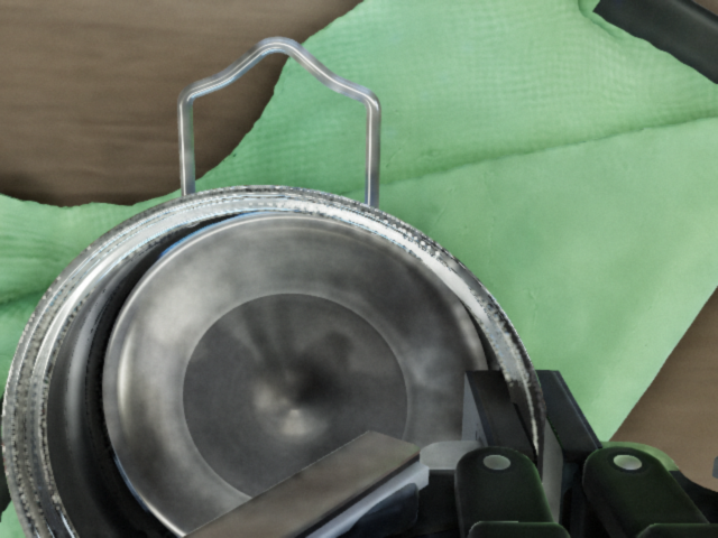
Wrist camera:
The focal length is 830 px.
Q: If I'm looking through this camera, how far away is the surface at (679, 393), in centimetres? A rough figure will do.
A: 20
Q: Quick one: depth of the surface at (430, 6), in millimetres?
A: 170
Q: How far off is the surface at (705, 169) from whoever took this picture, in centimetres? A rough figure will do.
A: 17
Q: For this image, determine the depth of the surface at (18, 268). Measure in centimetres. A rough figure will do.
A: 19
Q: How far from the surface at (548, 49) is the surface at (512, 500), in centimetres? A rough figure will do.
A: 10
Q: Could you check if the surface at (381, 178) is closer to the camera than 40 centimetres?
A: Yes
